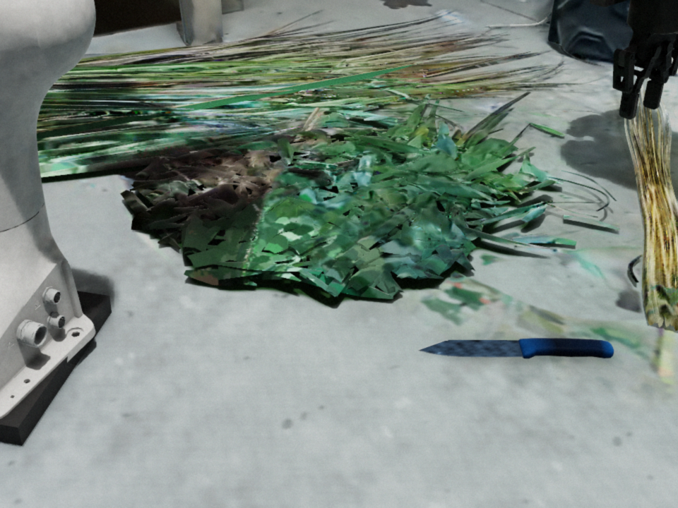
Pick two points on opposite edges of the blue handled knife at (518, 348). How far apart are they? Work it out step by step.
True size ≈ 19.9 cm
Edges: (422, 348), (612, 348)
Size in the image = 612 - 422 = 190 px
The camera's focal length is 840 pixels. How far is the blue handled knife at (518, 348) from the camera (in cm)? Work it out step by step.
Distance = focal length * true size / size in the image = 840 * 19.9 / 190 = 88.0 cm
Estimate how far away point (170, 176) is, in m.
1.146
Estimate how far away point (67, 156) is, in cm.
120.0
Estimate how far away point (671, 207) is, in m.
1.121
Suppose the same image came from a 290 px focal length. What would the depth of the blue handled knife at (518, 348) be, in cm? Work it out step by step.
Distance = focal length * true size / size in the image = 290 * 19.9 / 190 = 30.4 cm
